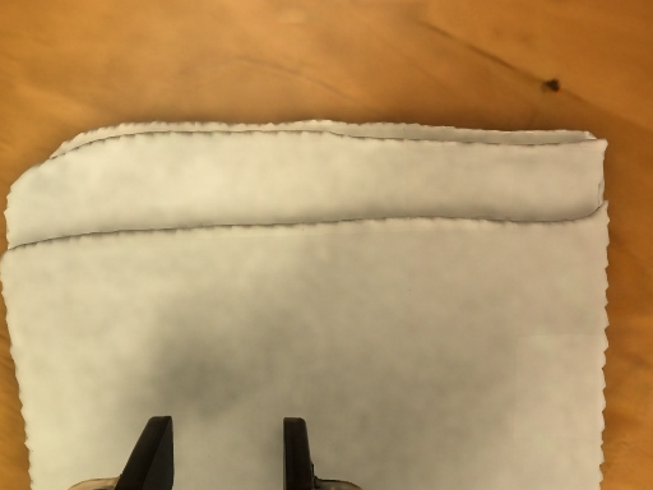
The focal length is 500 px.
**Tell me the distance from the viewpoint to point (151,346). (Unit: inches) Just the number.**
6.5

**Tell me the distance from the viewpoint to point (630,296). (Unit: inches) Just the number.**
7.7

**Tell me the distance from the viewpoint to point (46,15). (Unit: inches) Just the number.**
6.3

**Tell me the distance from the viewpoint to point (327,285). (Unit: inches) Just the number.**
6.6

